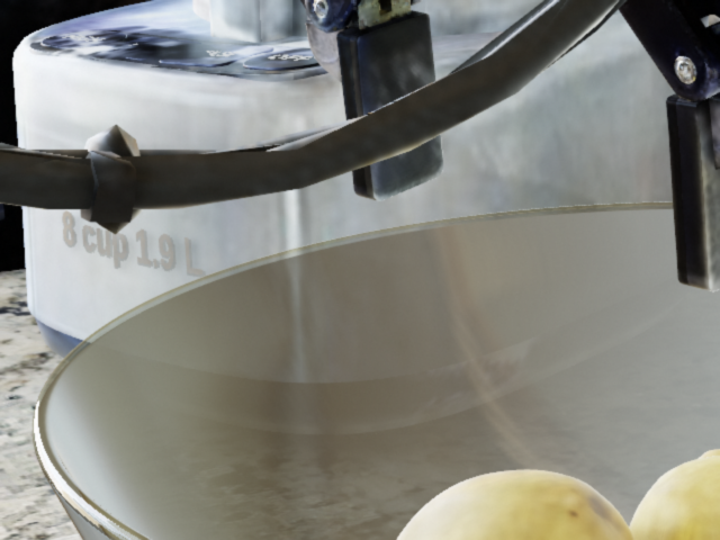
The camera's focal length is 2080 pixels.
Query: How much distance separates the camera from the spot at pixel [558, 36]?
[a] 55 millimetres
[b] 235 millimetres
[c] 145 millimetres
[d] 90 millimetres
Result: b
Query: Can you tell how far the spot at pixel [6, 399] is from the camera?
[a] 755 millimetres
[b] 398 millimetres
[c] 209 millimetres
Result: a
Query: Can you measure the spot at pixel [558, 36] to the spot at pixel [163, 282]?
[a] 457 millimetres
[b] 712 millimetres
Result: a
Query: hey which is further back, the spot at pixel [186, 232] or the spot at pixel [117, 206]
[a] the spot at pixel [186, 232]
[b] the spot at pixel [117, 206]
Result: a
